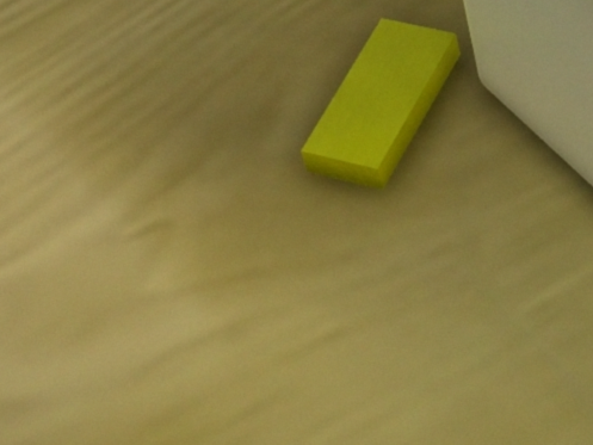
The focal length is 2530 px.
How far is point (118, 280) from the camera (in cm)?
58.2
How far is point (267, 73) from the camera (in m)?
0.618
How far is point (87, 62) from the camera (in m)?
0.632
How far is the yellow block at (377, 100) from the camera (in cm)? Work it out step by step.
Physical span ≈ 2.1 cm
Edges: (343, 81), (419, 124)
Span in pixels = √((419 - 343)² + (124 - 81)²) = 87 px
Depth = focal length · physical span / span in pixels = 2530 · 2.1 / 87 = 61.1 cm
